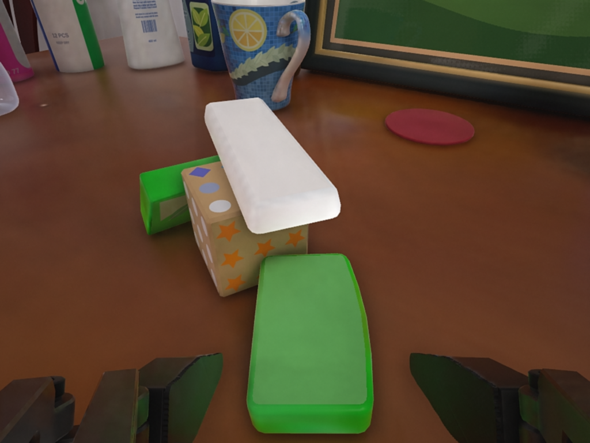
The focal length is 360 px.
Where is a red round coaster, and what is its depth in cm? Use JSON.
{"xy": [439, 122], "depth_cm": 37.3}
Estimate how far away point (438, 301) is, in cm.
19.0
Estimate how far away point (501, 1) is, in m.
0.39
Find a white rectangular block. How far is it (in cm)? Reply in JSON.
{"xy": [269, 203], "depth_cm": 14.8}
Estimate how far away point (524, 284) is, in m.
0.20
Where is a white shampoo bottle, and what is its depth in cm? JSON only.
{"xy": [141, 22], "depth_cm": 49.8}
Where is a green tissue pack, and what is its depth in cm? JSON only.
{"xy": [308, 389], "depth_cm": 13.1}
